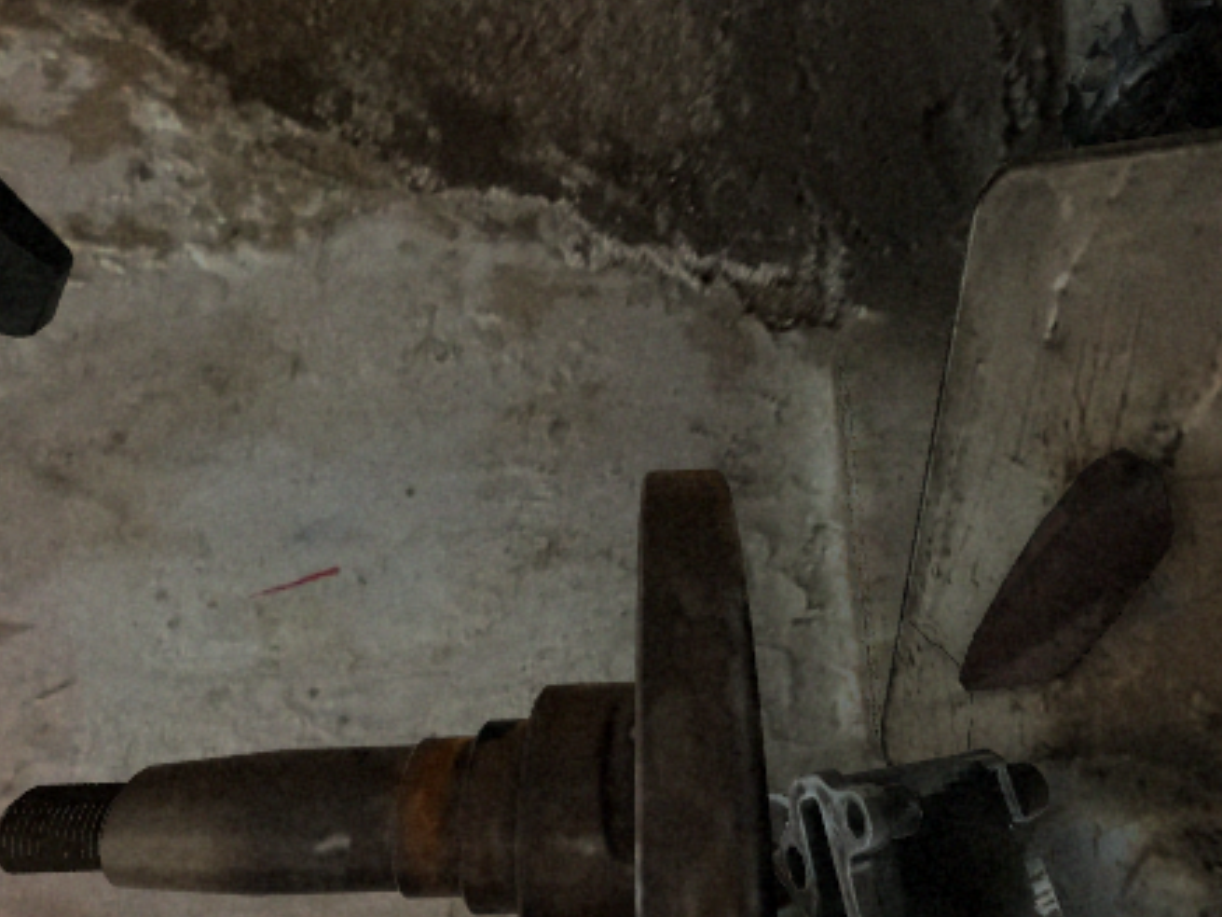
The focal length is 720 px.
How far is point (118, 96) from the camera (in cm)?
32.1
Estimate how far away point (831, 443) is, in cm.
42.6
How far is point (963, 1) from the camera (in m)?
0.499
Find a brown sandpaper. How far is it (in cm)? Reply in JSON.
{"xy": [1100, 532], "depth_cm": 20.6}
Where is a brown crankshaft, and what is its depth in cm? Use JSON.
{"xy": [602, 781], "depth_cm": 9.6}
